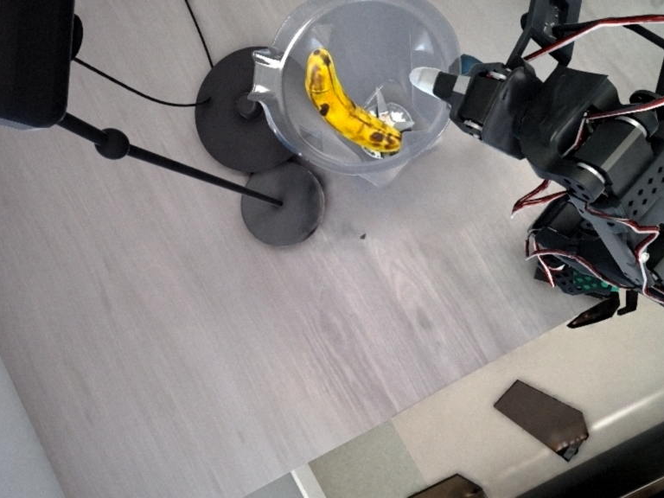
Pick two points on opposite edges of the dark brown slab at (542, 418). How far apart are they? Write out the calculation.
Real size ≈ 11.9 cm
Endpoints: (531, 434), (557, 399)
Size in the image = √((557 - 531)² + (434 - 399)²) = 44 px
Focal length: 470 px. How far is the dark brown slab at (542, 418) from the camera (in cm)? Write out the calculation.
Distance = focal length × real size / size in the image = 470 × 11.9 / 44 = 127.1 cm
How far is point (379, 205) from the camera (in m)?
0.625
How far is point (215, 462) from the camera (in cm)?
65.4
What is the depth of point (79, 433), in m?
0.695
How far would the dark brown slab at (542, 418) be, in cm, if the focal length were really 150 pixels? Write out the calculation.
Distance = focal length × real size / size in the image = 150 × 11.9 / 44 = 40.6 cm
